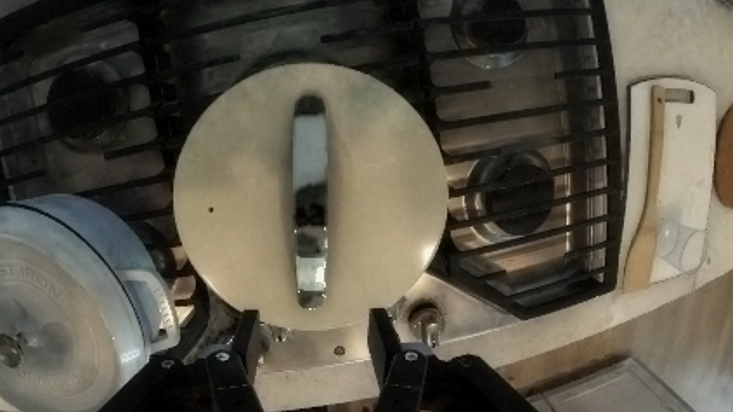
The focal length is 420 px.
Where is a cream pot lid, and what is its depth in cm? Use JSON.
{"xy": [305, 227], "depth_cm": 27.0}
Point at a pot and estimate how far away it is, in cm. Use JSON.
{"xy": [103, 234], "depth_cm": 35.1}
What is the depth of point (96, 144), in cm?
46.7
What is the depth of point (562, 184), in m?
0.48
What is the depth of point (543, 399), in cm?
146.8
